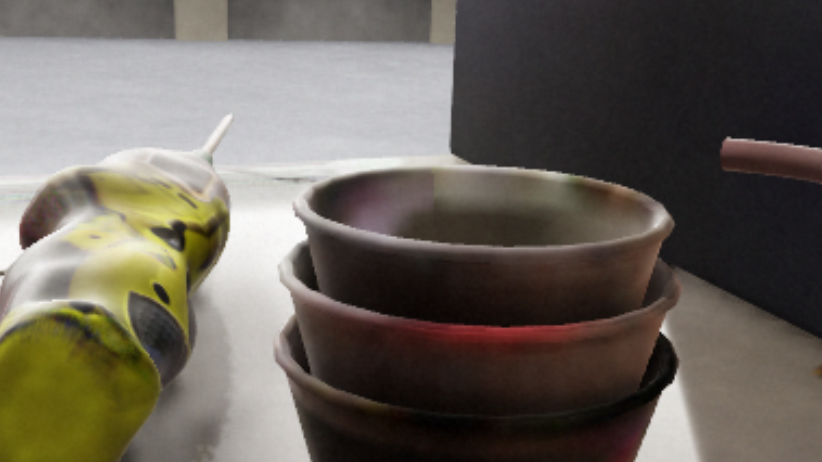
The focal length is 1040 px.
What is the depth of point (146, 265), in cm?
28.8
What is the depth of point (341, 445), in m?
0.209
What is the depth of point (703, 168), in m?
0.439
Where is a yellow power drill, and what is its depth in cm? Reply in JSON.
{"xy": [129, 222], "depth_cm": 31.6}
